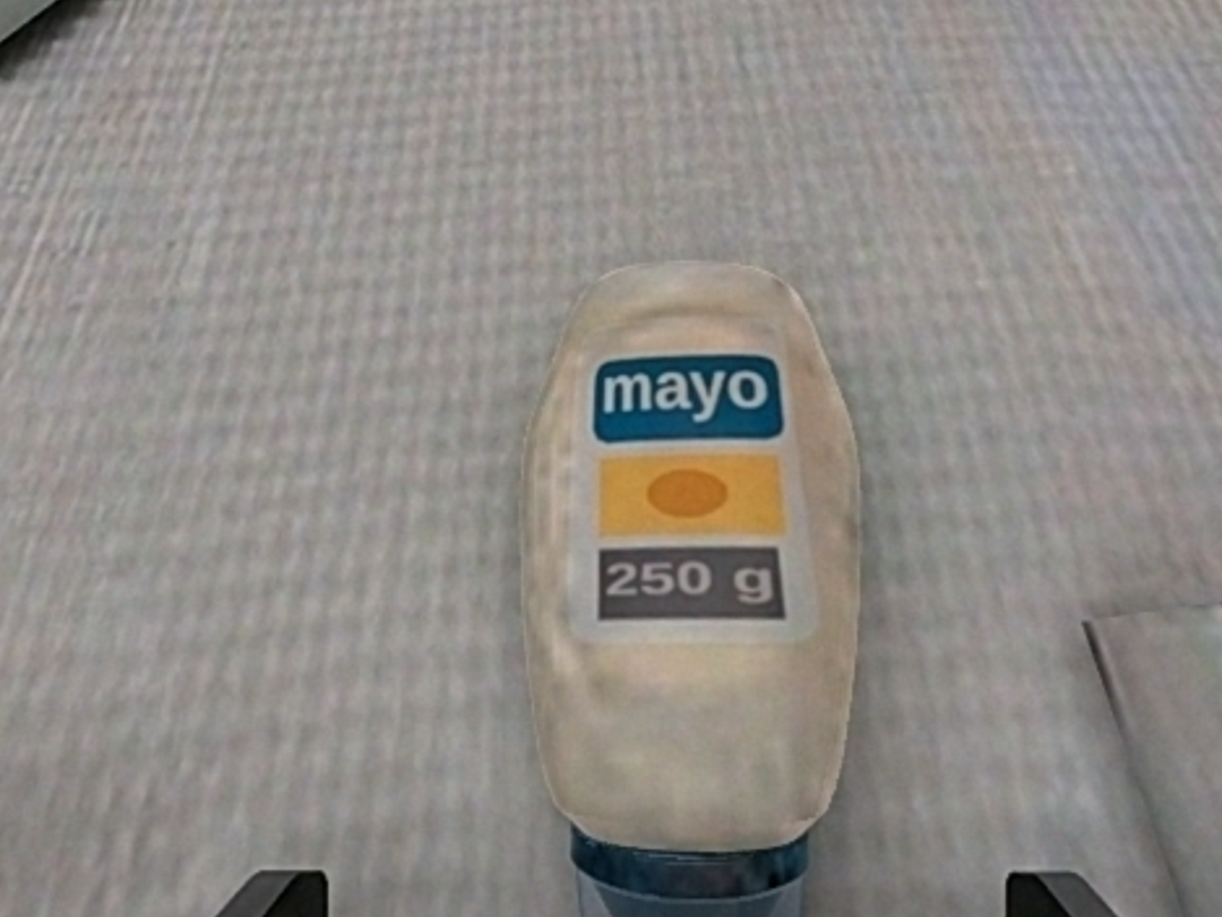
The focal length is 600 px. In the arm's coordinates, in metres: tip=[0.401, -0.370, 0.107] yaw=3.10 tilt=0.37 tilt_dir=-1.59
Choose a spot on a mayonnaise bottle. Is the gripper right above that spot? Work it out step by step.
Mayonnaise bottle: pixel (639, 735)
Going straight down, the gripper lands at: (667, 861)
Error right in the picture ≈ -0.005 m
Error up in the picture ≈ 0.018 m
Picture right, in the arm's axes = (cos(yaw), sin(yaw)) = (cos(3.10), sin(3.10)) = (-0.999, 0.042)
Picture up, in the arm's axes = (-sin(yaw), cos(yaw)) = (-0.042, -0.999)
Move = error right × picture right + error up × picture up = -0.005 × (-0.999, 0.042) + 0.018 × (-0.042, -0.999) = (0.004, -0.018) m
New position = tip + move = (0.401, -0.370) + (0.004, -0.018) = (0.405, -0.388) m
Length of the move = √(0.004² + (-0.018)²) = 0.018 m
Lined up (within 0.02 m)? 0.018 < 0.02, so yes
